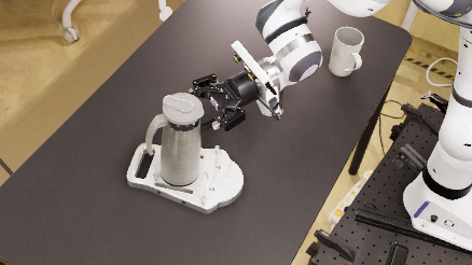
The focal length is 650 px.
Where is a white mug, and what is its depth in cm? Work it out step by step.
Location: (347, 46)
Edge pixels: (343, 76), (352, 27)
Span in pixels = sqrt((352 - 343)^2 + (76 - 27)^2) = 50 px
True span ≈ 14.3 cm
Distance = focal length * true span / span in pixels = 650 * 14.3 / 50 = 185.9 cm
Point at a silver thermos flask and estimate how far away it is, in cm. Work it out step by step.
Location: (174, 138)
Edge pixels: (147, 150), (200, 150)
Span in pixels = 200 - 147 = 53 px
True span ≈ 12.0 cm
Distance = focal length * true span / span in pixels = 650 * 12.0 / 53 = 147.2 cm
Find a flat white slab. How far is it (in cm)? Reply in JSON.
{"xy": [213, 189], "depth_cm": 158.0}
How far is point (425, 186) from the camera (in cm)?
152.3
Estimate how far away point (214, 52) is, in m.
1.914
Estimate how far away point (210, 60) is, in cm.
188.8
